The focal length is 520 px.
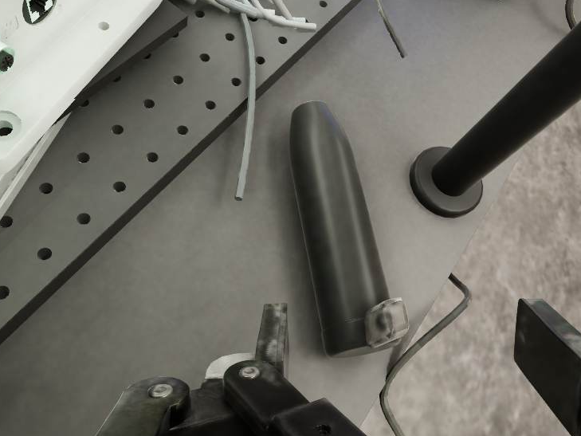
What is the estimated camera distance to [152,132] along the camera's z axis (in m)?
0.30

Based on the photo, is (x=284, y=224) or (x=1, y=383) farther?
(x=284, y=224)

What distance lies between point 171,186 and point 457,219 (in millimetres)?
186

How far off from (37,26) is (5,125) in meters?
0.05

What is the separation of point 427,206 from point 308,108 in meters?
0.10

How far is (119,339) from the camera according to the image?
264 mm

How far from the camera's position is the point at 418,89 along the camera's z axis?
0.39 metres

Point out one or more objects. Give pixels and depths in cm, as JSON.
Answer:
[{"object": "black cylinder", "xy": [365, 296], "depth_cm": 26.2}]

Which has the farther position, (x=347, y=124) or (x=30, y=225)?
(x=347, y=124)

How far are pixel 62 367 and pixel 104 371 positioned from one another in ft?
0.06

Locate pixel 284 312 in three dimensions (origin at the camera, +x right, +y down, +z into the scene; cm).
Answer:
(-0.2, 2.7, 15.1)

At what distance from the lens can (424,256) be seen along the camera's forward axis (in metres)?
0.33

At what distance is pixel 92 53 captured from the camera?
0.27m

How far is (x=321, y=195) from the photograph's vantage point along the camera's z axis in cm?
28.5

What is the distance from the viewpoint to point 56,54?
26.3 centimetres

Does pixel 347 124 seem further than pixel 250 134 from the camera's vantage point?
Yes

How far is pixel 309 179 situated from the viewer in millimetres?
292

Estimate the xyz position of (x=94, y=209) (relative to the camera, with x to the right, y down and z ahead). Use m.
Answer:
(-0.102, -0.005, 0.271)
